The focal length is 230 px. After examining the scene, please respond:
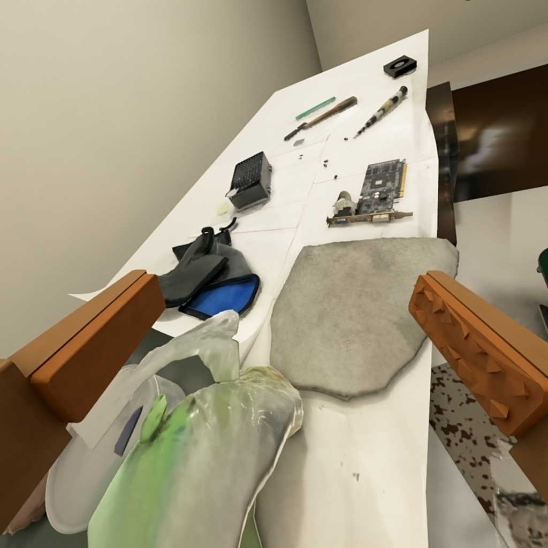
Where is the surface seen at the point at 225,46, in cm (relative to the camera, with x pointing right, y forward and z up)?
(-26.5, 125.2, 123.1)

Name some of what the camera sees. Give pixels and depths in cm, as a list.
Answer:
- grey towel (367, 284): 28.6 cm
- graphics card board (373, 196): 39.6 cm
- paint brush (349, 100): 64.1 cm
- black rectangular case (256, 168): 56.9 cm

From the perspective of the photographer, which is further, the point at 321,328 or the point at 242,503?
the point at 321,328

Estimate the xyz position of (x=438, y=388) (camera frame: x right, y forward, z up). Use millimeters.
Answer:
(590, 832, -411)

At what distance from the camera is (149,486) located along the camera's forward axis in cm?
18.2

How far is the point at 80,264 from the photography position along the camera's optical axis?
0.72 metres

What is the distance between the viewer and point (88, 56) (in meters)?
0.74

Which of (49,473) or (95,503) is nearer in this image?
(95,503)

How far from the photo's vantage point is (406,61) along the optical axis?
0.63 metres

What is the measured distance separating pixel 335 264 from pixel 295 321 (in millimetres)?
98

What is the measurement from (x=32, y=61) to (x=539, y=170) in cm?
203.8

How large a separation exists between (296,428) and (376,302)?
161 millimetres

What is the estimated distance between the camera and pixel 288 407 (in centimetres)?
18.8

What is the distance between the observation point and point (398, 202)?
0.36 m

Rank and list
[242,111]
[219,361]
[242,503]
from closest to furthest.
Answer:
[242,503]
[219,361]
[242,111]

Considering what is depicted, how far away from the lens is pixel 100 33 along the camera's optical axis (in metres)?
0.76

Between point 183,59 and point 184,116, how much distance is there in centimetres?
25.2

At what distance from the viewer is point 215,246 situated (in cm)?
51.4
